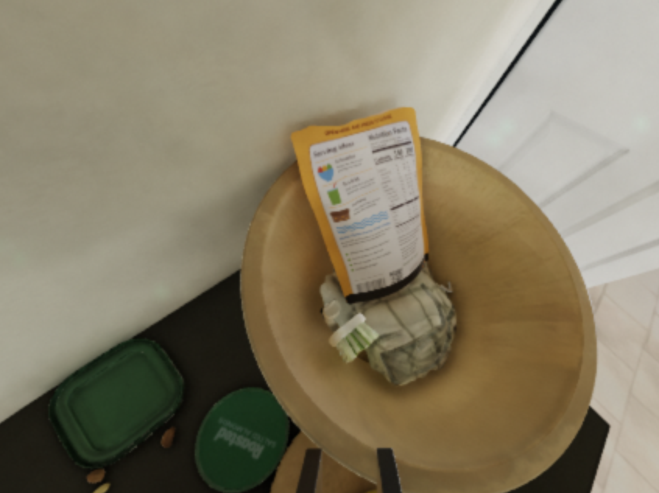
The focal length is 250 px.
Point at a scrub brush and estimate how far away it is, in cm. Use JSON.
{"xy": [357, 336], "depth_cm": 21.3}
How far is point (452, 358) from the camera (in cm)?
29.6
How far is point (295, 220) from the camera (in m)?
0.244
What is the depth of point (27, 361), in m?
0.196
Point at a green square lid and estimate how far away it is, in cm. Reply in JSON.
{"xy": [108, 430], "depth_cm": 23.7}
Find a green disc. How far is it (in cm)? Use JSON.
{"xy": [242, 440], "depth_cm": 25.3}
